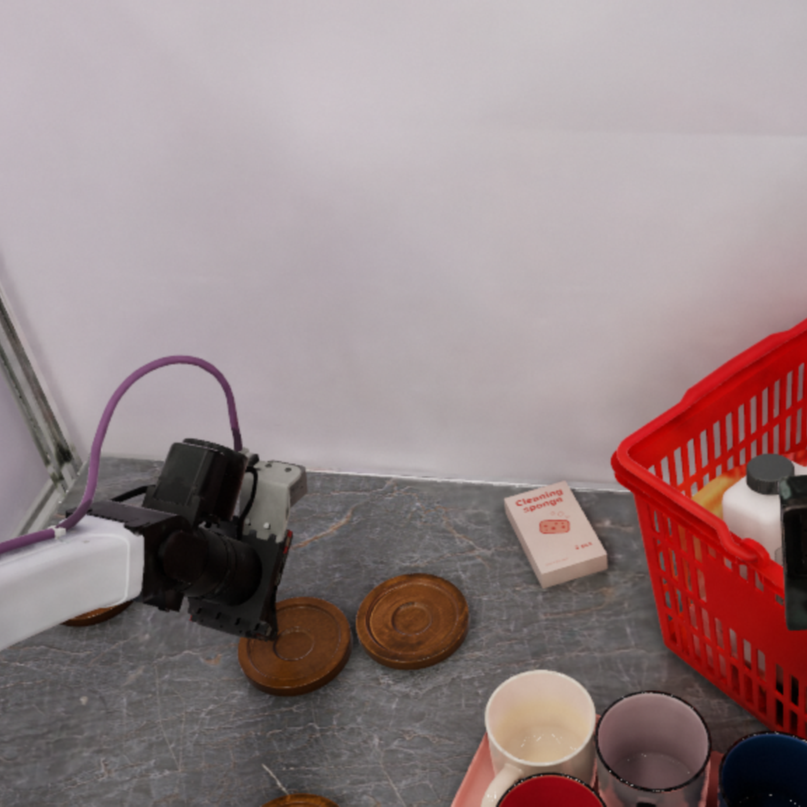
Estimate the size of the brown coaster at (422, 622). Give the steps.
Actual span ≈ 11.1 cm
Edge pixels: (355, 621), (469, 621)
Span in the image = 469 − 355 = 114 px
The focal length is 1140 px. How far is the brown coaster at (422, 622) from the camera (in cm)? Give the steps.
Depth = focal length × actual span ÷ span in the image = 1140 × 11.1 ÷ 114 = 111.0 cm
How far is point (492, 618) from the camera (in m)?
1.107
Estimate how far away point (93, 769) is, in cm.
103.3
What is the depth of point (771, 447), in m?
1.041
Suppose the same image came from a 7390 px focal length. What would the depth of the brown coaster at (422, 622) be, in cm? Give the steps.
Depth = focal length × actual span ÷ span in the image = 7390 × 11.1 ÷ 114 = 719.6 cm
